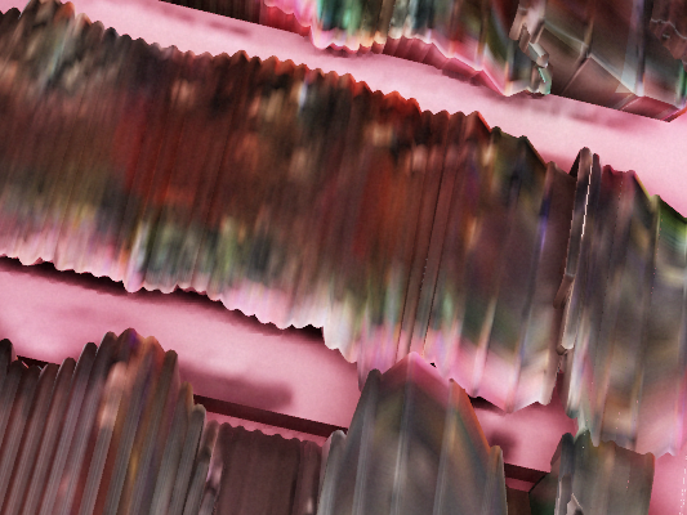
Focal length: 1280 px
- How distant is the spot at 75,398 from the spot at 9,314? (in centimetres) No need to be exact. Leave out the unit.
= 4
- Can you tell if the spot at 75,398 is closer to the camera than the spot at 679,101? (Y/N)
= Y
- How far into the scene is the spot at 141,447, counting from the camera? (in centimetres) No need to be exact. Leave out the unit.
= 29
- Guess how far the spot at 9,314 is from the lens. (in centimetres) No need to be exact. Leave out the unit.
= 31
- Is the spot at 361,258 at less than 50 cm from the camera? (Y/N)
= Y
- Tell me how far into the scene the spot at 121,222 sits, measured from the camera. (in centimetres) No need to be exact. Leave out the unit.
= 30
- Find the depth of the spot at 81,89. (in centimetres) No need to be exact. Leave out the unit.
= 31
